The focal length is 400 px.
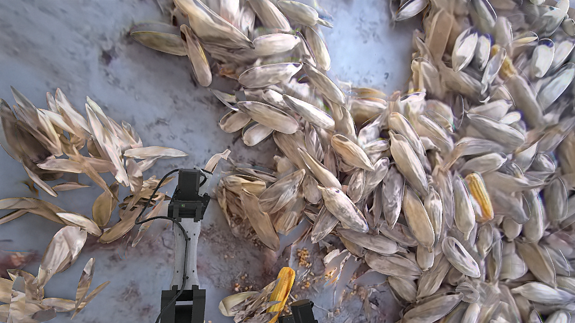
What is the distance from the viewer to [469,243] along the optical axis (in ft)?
4.760

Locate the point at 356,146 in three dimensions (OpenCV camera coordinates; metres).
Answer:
(0.228, -0.049, 1.338)

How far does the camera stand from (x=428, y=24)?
166.8 centimetres

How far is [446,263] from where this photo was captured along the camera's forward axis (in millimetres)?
1397

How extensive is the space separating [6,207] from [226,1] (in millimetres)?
928

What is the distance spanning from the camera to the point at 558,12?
5.564 ft

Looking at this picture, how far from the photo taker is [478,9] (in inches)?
63.48

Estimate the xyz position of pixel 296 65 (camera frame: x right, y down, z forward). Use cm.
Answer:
(3.0, -33.6, 141.0)

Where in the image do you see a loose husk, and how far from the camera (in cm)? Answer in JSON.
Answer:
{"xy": [32, 133], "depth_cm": 113.6}

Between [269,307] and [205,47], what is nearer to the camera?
[269,307]

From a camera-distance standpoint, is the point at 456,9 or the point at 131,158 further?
the point at 456,9

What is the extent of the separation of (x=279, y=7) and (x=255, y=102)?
40.8 cm

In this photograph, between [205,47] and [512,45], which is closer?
[205,47]

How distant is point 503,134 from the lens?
1.470 m

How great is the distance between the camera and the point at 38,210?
3.715 feet

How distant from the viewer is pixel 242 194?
1330 millimetres

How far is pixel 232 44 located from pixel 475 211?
101.9cm

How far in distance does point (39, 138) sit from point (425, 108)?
1.298 metres

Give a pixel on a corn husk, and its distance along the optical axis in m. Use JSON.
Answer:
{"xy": [408, 292], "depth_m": 1.378}
